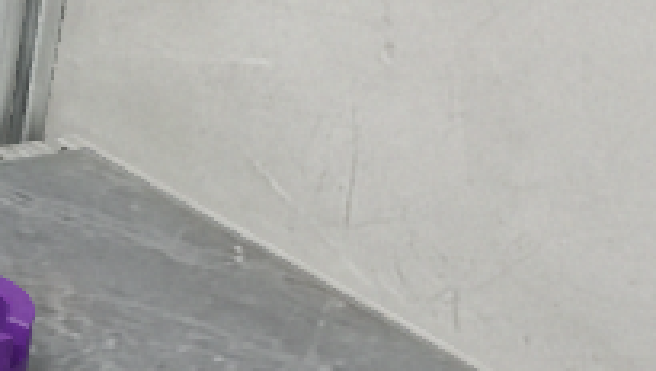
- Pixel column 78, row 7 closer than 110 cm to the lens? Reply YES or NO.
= YES
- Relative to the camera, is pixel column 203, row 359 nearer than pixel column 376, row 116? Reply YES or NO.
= YES
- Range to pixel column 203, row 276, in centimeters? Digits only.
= 45.4
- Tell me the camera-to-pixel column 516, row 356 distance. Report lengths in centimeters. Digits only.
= 46.4
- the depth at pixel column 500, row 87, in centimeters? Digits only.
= 45.6
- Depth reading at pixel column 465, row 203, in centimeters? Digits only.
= 46.9
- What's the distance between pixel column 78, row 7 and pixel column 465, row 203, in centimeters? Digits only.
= 19.0
